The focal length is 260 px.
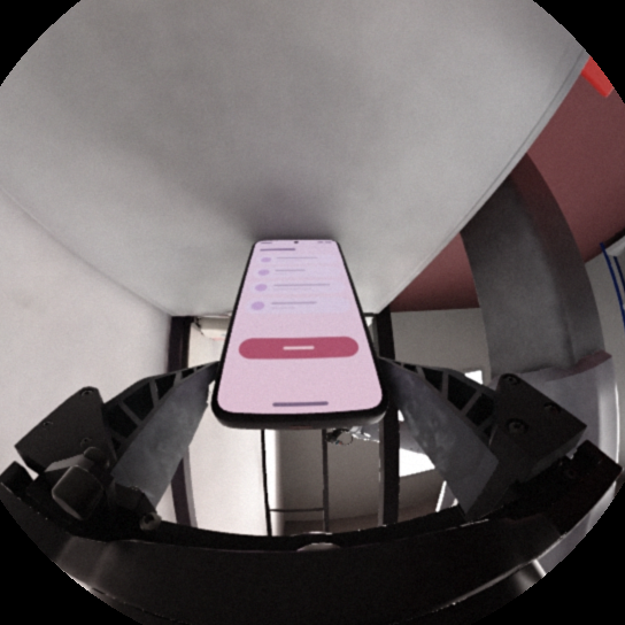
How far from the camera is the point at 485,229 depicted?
0.768 ft

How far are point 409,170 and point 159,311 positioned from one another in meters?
0.421

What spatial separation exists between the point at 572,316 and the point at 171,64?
0.319m

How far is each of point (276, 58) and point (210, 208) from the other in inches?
4.55

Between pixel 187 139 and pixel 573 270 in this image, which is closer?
pixel 187 139

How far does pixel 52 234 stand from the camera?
147 mm

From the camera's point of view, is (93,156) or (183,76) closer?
(183,76)

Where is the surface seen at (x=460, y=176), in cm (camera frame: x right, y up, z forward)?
(9.9, 8.8, 13.2)

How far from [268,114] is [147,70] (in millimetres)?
64

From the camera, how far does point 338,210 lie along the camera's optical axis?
173 millimetres

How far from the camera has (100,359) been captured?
23.1cm

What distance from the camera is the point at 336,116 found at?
0.097 meters

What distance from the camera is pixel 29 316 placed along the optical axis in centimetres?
12.5

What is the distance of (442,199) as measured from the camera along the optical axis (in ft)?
0.514

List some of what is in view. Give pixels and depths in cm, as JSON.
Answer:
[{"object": "phone", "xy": [294, 344], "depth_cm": 11.9}]

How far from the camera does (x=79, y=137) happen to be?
7.4cm

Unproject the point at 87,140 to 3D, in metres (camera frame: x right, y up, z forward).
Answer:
(-0.128, 0.094, 0.079)

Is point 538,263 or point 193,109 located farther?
point 538,263
